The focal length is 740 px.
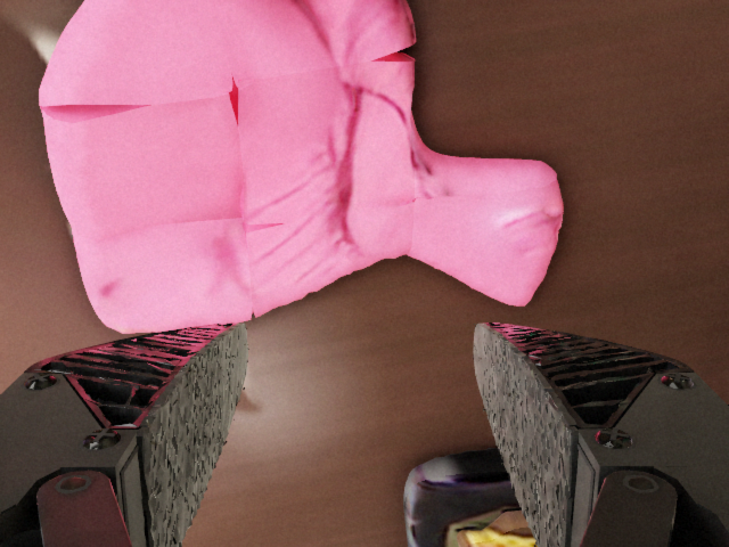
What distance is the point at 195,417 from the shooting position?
126 mm

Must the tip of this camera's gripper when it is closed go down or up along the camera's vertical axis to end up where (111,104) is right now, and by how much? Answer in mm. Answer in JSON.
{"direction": "up", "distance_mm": 92}

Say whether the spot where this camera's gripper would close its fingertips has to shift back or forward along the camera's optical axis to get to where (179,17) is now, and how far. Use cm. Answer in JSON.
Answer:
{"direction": "forward", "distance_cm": 16.7}

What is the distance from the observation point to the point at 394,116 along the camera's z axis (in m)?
0.394

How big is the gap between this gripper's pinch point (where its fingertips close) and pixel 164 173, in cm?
23.1

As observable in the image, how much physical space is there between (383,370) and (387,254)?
0.334ft

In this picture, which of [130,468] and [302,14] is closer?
[130,468]

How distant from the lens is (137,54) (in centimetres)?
33.5

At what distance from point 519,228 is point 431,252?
0.055m

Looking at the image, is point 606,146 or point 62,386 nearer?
point 62,386

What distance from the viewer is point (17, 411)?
106 millimetres

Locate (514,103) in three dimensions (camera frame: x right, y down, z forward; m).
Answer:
(0.087, -0.099, 0.430)

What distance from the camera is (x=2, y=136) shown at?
38.9cm

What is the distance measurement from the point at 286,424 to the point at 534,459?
40.6cm

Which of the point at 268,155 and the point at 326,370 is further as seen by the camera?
the point at 326,370

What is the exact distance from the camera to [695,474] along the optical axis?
0.294 feet

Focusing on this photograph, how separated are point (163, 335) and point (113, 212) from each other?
25.8cm

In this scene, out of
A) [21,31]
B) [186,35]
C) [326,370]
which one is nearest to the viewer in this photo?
[186,35]

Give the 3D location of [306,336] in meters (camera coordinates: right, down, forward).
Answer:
(-0.037, 0.041, 0.480)

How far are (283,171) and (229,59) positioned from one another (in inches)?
2.48

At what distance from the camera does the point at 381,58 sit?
38.6 cm

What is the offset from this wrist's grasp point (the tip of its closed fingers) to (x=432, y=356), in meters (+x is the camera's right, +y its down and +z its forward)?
(0.047, 0.041, 0.332)

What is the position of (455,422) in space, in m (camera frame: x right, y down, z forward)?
(0.066, 0.108, 0.536)

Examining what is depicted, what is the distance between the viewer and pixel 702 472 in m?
0.090

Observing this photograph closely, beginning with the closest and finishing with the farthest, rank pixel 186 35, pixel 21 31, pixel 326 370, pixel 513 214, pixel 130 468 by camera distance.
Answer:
pixel 130 468 < pixel 186 35 < pixel 21 31 < pixel 513 214 < pixel 326 370

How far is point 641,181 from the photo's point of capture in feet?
1.541

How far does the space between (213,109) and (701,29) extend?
28.5 cm
